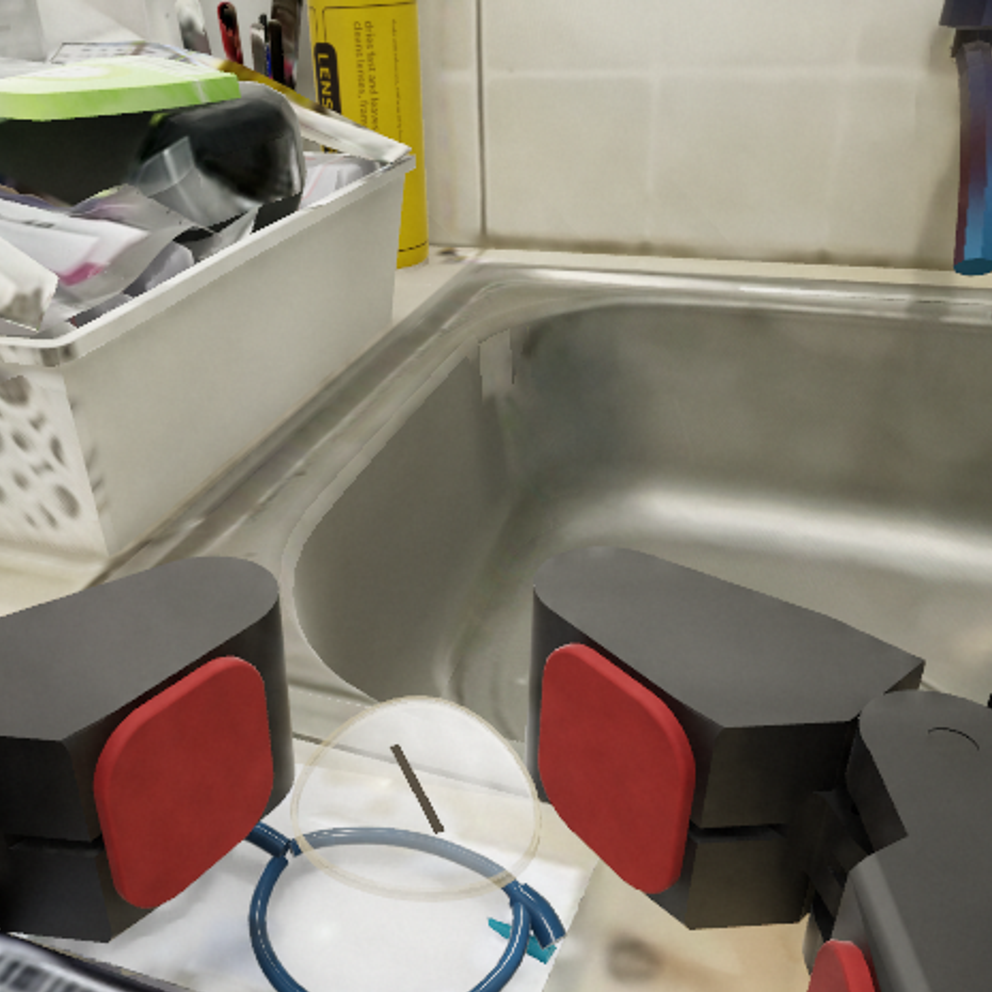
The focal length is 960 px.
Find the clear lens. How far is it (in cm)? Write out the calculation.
Position in the image: (423, 822)
Edges: (290, 798), (537, 798)
Size in the image = 537 - 290 = 247 px
Real size ~ 4.2 cm
Depth = focal length * real size / size in the image = 960 * 4.2 / 247 = 16.3 cm
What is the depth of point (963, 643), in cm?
46.4
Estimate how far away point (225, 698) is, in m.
0.14
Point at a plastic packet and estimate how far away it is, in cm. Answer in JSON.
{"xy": [122, 242], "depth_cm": 31.0}
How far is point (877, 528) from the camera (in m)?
0.52
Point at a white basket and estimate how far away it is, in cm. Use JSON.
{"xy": [133, 446], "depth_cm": 29.9}
